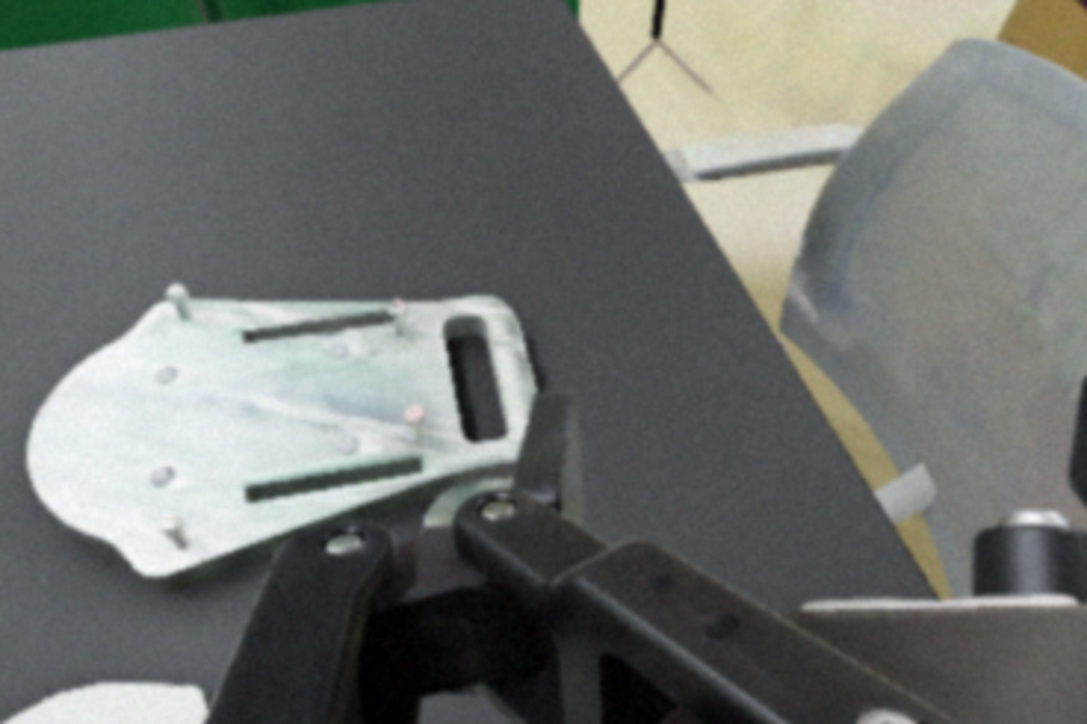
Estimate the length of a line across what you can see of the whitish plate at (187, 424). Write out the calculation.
Physical span ≈ 28.2 cm
Edges: (32, 487), (516, 320)
Span in the image = sqrt((516 - 32)^2 + (487 - 320)^2) = 512 px
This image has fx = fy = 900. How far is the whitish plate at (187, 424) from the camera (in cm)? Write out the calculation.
Depth = focal length * physical span / span in the image = 900 * 28.2 / 512 = 49.6 cm
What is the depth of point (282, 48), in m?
0.764
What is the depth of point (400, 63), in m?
0.765
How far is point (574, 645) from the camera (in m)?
0.095
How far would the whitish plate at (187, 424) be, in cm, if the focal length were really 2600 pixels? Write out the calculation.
Depth = focal length * physical span / span in the image = 2600 * 28.2 / 512 = 143.2 cm
